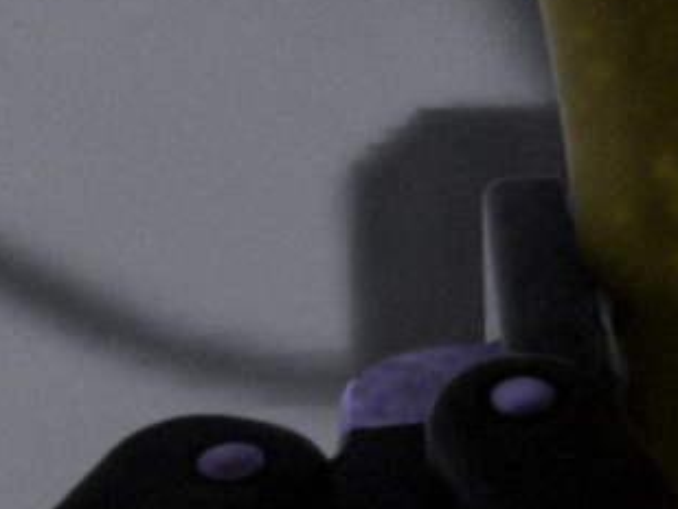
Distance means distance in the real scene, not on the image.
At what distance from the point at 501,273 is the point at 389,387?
15 mm

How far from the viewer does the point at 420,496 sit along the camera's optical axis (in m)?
0.124

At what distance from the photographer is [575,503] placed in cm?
11.0

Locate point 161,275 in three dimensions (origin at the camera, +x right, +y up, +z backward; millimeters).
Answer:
(-19, -2, -208)

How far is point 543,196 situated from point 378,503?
1.68 inches

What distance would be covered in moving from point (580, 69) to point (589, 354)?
0.020 m

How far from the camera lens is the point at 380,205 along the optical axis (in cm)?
20.4

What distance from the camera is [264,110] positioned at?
200 mm

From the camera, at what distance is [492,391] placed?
12.2cm

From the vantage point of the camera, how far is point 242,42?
19.7cm

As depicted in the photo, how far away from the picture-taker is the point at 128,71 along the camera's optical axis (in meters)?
0.198

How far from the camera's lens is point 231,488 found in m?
0.114

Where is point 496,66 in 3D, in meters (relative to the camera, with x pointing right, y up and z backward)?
(0.016, 0.019, -0.198)

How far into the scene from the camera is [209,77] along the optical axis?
0.199 metres

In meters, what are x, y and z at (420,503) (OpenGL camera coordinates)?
(0.005, -0.016, -0.123)
